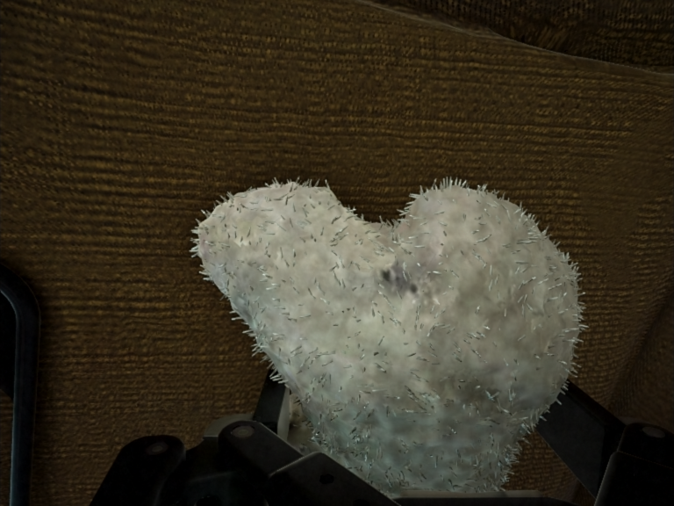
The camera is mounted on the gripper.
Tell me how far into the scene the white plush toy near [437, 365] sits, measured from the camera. 11.0 cm
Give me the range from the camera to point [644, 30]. 17.6 cm
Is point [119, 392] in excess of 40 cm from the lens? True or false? False
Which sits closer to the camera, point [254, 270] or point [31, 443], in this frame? Point [254, 270]
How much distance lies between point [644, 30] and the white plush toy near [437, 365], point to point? 16.7 cm
